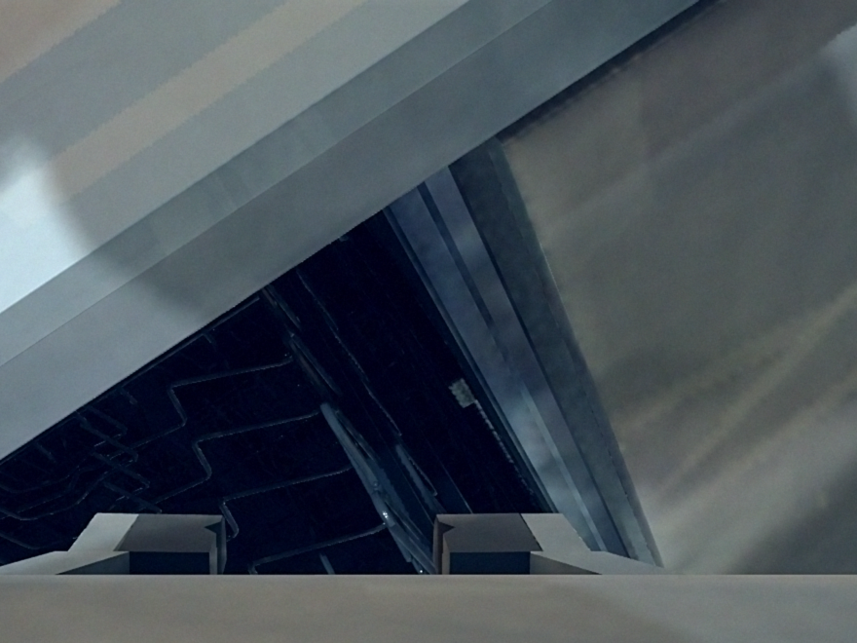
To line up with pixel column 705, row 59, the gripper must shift right.
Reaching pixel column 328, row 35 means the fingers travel 0 millimetres to the left, 79 millimetres up and 122 millimetres forward.
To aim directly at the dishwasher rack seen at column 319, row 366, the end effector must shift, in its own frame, down.
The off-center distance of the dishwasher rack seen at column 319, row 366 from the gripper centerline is 4 millimetres to the left.
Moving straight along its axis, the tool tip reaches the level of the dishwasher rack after 294 millimetres.
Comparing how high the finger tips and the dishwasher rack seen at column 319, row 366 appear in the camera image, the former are lower.
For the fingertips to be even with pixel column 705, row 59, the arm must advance 187 millimetres.
